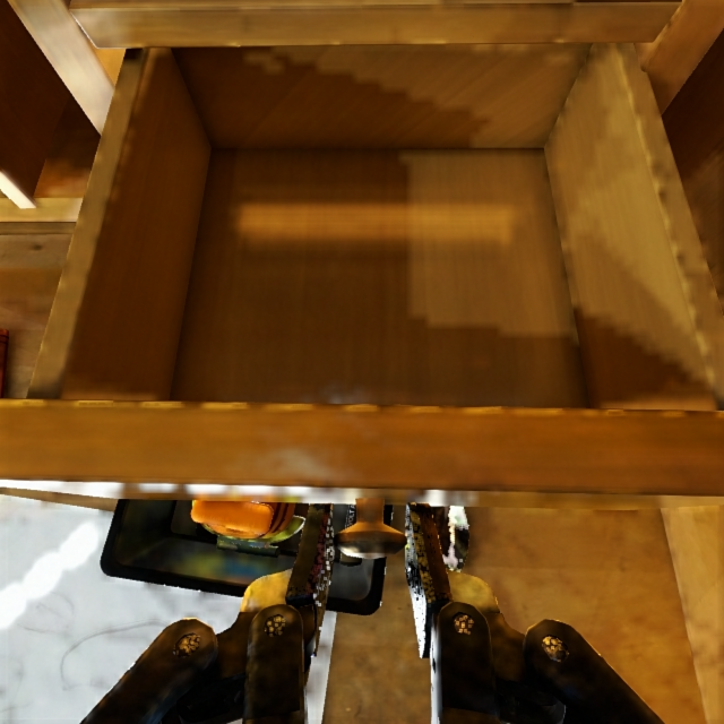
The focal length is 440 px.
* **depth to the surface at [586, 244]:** 18.2 cm.
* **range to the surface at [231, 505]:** 25.5 cm.
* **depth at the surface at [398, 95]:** 20.0 cm.
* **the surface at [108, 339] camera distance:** 13.8 cm.
